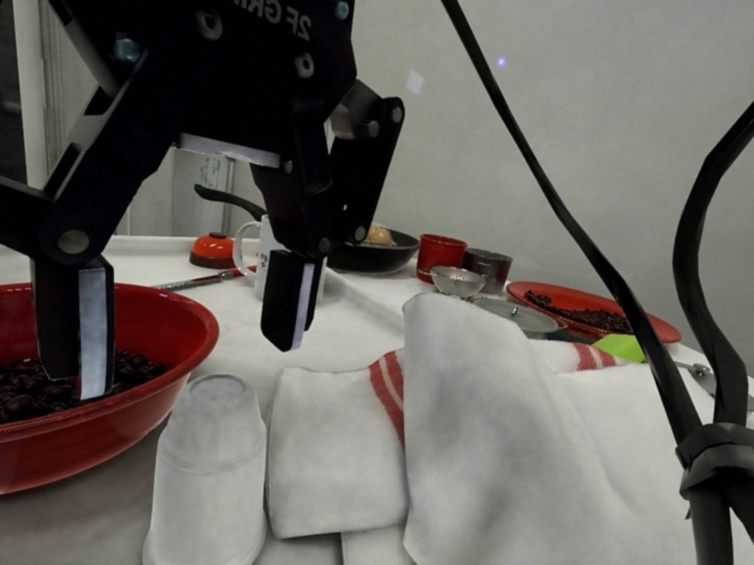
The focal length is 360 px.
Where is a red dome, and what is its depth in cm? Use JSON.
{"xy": [213, 247], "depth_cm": 49.6}
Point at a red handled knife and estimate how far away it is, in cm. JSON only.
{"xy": [233, 272], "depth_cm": 47.5}
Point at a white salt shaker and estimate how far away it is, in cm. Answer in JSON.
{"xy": [195, 531], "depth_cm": 12.6}
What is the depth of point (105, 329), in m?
0.093
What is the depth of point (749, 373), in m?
0.777
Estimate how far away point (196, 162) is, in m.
1.289
